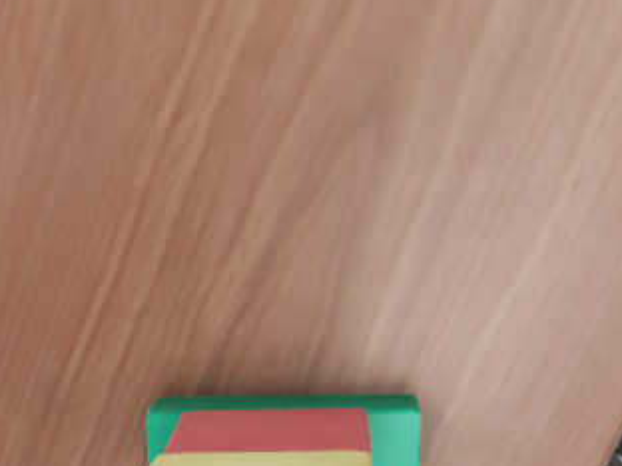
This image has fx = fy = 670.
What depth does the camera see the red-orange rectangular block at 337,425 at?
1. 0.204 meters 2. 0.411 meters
1. 0.204 meters
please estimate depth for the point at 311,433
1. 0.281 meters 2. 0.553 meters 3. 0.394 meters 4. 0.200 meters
4. 0.200 meters
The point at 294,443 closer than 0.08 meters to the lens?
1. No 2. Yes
1. No
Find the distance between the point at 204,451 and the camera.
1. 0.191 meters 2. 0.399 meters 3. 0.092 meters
1. 0.191 meters
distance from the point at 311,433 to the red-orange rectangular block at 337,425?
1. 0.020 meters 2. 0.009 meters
2. 0.009 meters
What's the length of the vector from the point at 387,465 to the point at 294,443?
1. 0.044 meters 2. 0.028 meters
1. 0.044 meters
